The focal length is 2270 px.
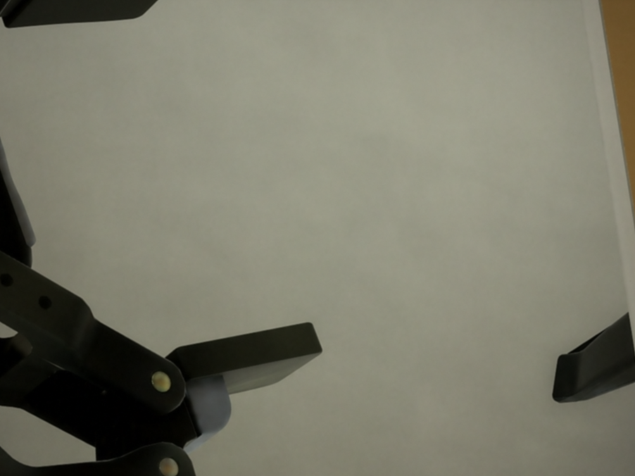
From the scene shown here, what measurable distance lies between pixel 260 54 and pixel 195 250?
0.308 feet

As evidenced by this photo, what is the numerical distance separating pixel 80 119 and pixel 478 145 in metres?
0.172

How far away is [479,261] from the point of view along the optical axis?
96.8cm

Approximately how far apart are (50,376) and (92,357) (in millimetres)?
24

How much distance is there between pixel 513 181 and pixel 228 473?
0.177m

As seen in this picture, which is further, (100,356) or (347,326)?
(347,326)

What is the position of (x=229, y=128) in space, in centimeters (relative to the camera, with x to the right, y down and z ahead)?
(-3.8, -4.7, 98.2)

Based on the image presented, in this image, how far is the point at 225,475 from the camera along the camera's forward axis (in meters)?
0.937

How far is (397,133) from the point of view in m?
0.984

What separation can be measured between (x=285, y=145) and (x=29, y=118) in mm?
111

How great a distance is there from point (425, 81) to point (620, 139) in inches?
21.05

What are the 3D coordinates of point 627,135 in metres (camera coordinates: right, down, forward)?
(0.063, -0.021, 0.459)

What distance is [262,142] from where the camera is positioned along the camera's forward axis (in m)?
0.981

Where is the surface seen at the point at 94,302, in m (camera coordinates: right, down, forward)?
(-0.094, 0.027, 0.957)

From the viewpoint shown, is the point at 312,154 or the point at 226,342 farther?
the point at 312,154

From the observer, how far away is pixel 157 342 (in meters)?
0.953

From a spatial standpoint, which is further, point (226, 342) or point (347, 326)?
point (347, 326)

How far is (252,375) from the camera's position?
486mm

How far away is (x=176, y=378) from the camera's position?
0.462m

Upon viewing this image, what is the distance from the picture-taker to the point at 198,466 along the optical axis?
3.076 feet

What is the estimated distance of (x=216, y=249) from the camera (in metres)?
0.966
